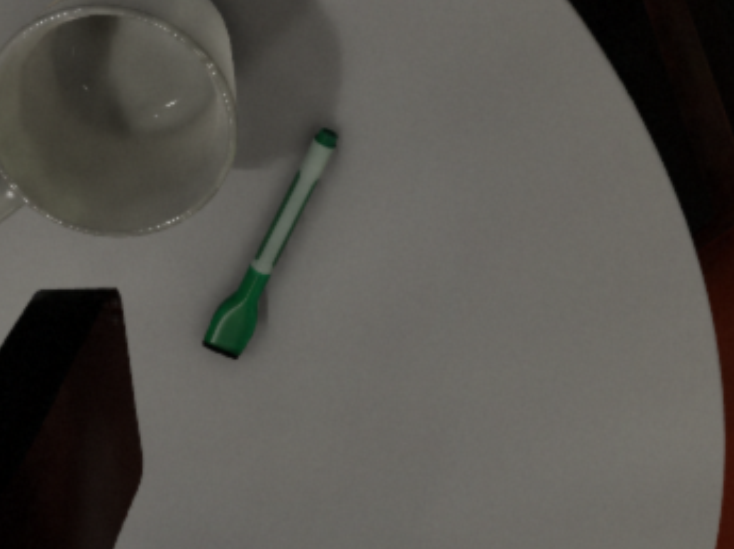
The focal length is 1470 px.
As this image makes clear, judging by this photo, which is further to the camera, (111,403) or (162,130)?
(162,130)

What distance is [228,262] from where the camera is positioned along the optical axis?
0.692m

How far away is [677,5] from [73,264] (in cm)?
76.5

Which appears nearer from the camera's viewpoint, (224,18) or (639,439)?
(224,18)

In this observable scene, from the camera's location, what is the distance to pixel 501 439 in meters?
0.739

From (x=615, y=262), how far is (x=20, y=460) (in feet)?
1.952

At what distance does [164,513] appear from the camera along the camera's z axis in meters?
0.759

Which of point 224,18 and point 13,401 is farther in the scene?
point 224,18

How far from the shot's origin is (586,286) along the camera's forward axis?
2.290ft

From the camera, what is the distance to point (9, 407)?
122 mm

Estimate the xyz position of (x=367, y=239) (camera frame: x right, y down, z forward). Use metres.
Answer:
(0.000, -0.016, 0.686)

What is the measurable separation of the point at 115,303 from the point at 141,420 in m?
0.603

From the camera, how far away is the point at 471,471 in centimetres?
74.8

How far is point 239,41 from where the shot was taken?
64.1 cm

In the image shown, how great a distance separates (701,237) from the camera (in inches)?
41.63

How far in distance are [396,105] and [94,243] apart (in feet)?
0.500

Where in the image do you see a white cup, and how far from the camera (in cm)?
[111, 77], 64.0 cm

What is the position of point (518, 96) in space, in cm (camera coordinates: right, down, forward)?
(6.7, -7.9, 65.3)
